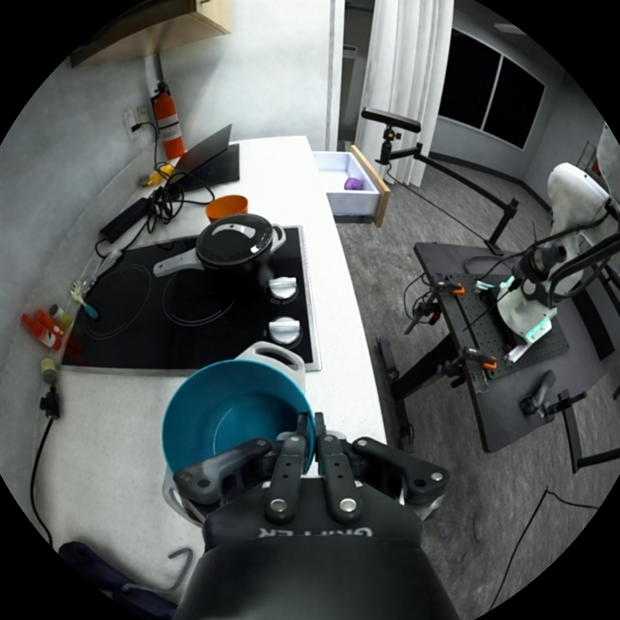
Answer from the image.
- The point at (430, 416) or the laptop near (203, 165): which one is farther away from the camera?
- the point at (430, 416)
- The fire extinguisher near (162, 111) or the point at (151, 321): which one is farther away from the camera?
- the fire extinguisher near (162, 111)
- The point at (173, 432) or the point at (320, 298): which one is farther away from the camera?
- the point at (320, 298)
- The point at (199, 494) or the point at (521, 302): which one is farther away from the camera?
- the point at (521, 302)
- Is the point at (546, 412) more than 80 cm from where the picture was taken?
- no
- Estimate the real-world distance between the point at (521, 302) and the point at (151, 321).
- 74.3 cm
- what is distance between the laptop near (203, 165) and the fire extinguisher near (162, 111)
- 35.3 cm
